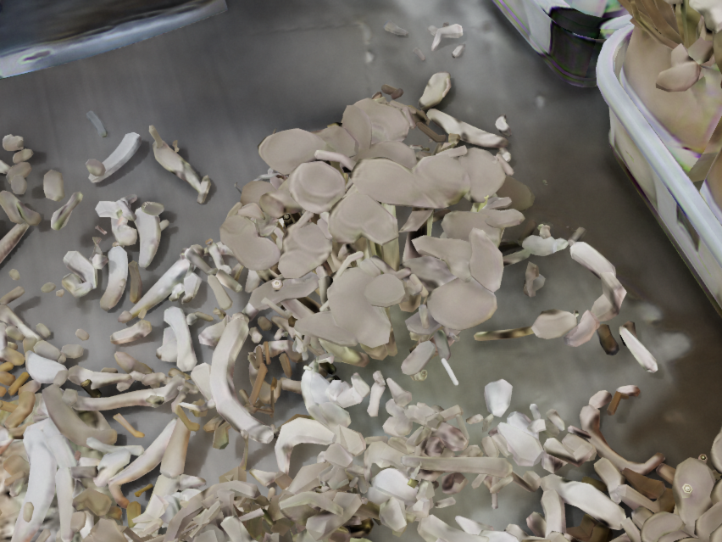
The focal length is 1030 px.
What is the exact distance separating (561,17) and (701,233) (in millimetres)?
193

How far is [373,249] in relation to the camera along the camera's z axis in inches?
26.83

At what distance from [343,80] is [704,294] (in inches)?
12.37

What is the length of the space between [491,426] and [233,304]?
19.0 cm

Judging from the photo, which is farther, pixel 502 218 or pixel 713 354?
pixel 713 354

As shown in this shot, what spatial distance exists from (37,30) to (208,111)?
0.545 ft

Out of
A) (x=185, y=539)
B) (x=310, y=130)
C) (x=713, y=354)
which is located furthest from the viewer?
(x=310, y=130)

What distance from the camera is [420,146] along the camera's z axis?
1.970 feet

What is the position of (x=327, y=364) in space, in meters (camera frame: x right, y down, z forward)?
(-0.021, 0.059, 0.653)

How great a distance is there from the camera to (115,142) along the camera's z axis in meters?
0.772

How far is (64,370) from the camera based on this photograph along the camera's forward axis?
25.11 inches

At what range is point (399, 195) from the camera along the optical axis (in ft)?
1.860

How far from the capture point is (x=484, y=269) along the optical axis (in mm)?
568

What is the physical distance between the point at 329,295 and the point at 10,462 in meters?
0.229

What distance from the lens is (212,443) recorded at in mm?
643

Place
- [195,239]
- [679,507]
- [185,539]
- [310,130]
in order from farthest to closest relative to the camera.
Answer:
1. [310,130]
2. [195,239]
3. [679,507]
4. [185,539]

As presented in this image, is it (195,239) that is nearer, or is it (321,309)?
(321,309)

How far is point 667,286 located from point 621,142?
107mm

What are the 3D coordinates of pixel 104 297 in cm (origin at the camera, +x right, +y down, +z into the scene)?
(-17.2, 1.8, 69.2)

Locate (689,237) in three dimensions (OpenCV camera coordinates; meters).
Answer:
(0.216, -0.022, 0.676)

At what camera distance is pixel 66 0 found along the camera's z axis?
84.7 centimetres

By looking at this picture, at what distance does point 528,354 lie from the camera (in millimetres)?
673
